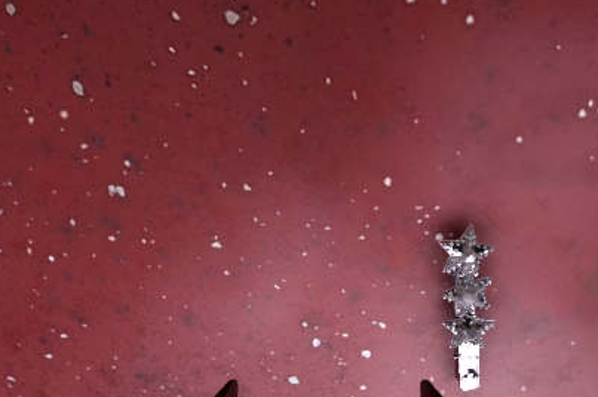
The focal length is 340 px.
fingertips to the silver star hair clip at column 463, row 298, forward component along the gripper's pointing direction only?
roughly 0.035m
gripper-frame offset to the spot at pixel column 454, row 286?
right 0.043m, then up 0.008m, then forward 0.038m
Which side would I find the silver star hair clip at column 463, row 298 on relative to my fingers, left or right?
right
gripper to the spot at pixel column 466, row 259 move?? left right up down fwd back
right 0.044m, then up 0.020m, then forward 0.033m
